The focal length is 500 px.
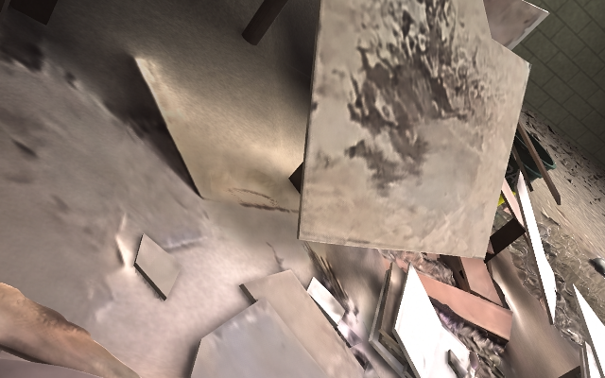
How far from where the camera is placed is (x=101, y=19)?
113.5cm

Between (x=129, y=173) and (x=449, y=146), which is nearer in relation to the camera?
(x=129, y=173)

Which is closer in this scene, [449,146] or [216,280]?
[216,280]

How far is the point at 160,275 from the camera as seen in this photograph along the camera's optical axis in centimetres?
70.5

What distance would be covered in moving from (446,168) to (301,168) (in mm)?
314

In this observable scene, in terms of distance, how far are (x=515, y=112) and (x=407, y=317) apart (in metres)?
0.514

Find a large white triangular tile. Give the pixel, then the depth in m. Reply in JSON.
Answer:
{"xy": [596, 328], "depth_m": 1.182}

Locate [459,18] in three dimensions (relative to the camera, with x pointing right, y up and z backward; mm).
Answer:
(299, 324, -946)

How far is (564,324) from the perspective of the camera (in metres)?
1.563

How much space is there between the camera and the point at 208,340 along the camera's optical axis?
664 millimetres

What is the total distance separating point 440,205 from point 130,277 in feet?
1.997

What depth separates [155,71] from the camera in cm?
111.8

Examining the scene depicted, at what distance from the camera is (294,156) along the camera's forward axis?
122.9 cm

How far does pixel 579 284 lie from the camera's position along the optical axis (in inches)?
74.59

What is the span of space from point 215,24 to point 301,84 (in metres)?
0.318

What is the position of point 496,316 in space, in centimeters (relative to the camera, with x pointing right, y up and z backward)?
(47.1, -30.9, -120.9)

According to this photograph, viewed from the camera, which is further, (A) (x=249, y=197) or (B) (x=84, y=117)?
(A) (x=249, y=197)

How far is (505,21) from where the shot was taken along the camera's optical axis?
1067 millimetres

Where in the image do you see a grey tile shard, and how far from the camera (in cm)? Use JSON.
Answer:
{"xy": [150, 254], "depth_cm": 72.2}

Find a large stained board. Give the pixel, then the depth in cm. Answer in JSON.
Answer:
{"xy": [413, 174], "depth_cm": 93.9}
